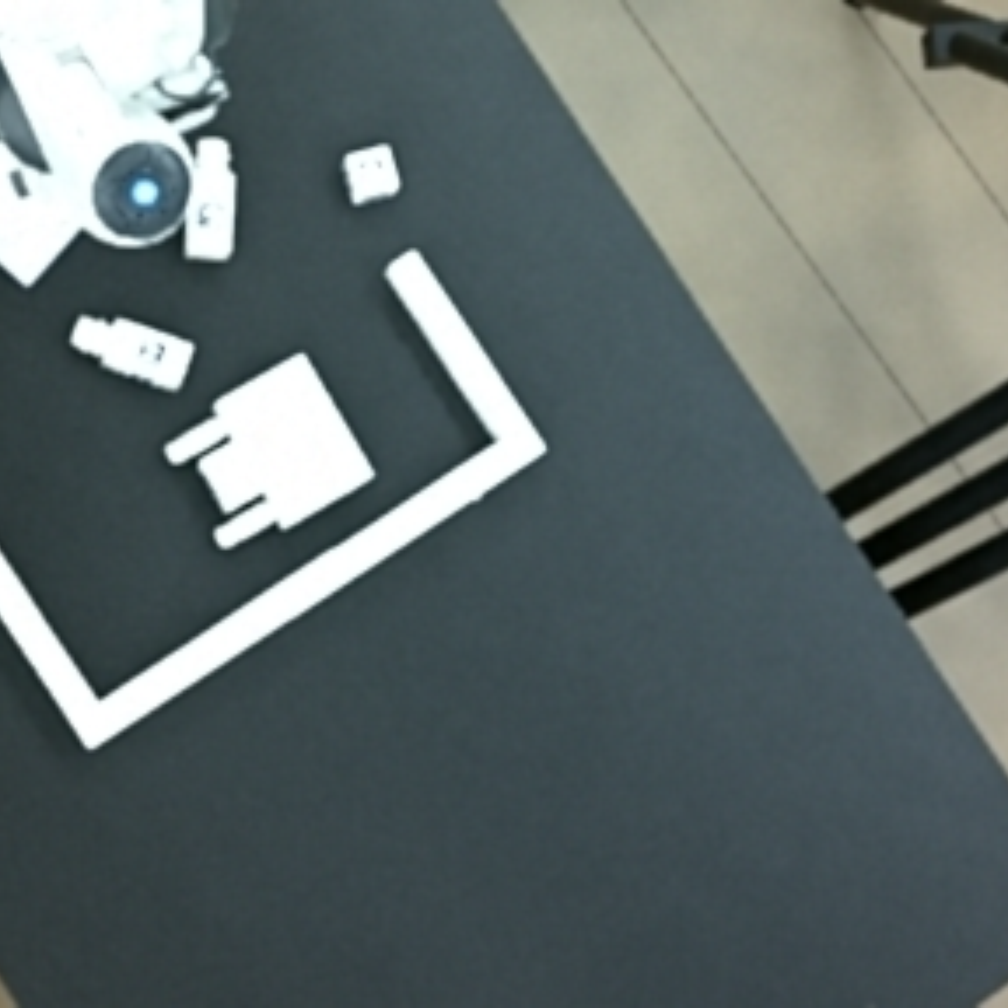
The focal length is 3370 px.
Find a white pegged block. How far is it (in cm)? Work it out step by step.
Position in the image: (285, 439)
Edges: (230, 395), (301, 517)
Apparent span = √((301 - 230)² + (517 - 395)²) = 141 px
Actual span ≈ 10.1 cm
Distance = focal length × actual span / apparent span = 3370 × 10.1 / 141 = 241.4 cm
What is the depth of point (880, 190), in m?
3.299
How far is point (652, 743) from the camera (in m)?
2.463
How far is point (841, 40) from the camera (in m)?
3.309
